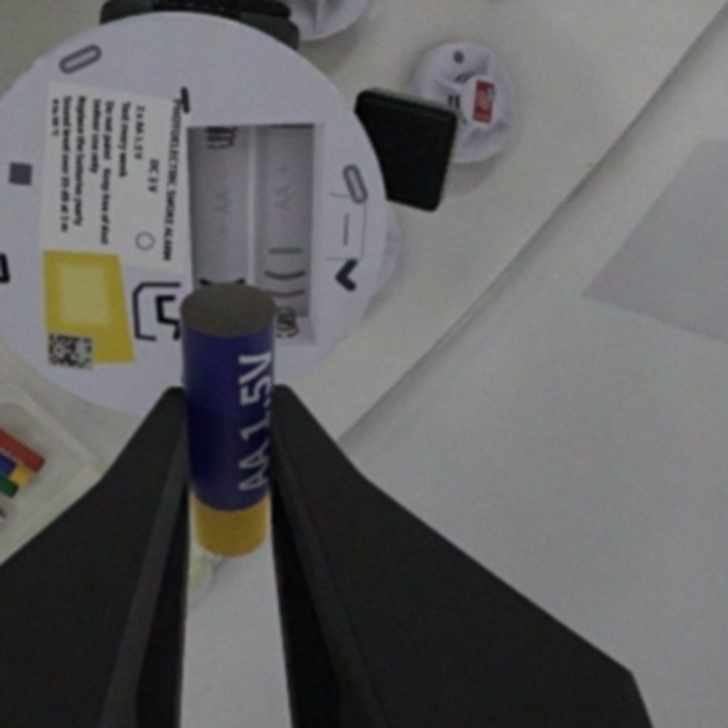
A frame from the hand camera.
Less than 6 cm between the lens and the white smoke detector at (123, 196)?
No.
What depth would a depth sensor at the camera report for the spot at pixel (139, 470)? Answer in cm.
I'd say 7.9 cm.
Need the closer of the spot at pixel (444, 143) and the spot at pixel (548, 647) to the camera.
It's the spot at pixel (548, 647).
So is the spot at pixel (356, 157) further from the camera than 7 cm, would you say?
Yes.
Which object lies further away from the lens, the spot at pixel (9, 602) or the spot at pixel (94, 293)?
My answer is the spot at pixel (94, 293).
10 cm: is the spot at pixel (352, 165) farther than that from the camera?
Yes.
What's the straight distance from the white smoke detector at (123, 196) over to the spot at pixel (352, 165)? Answer in cm.
Around 5.0 cm, point to point.
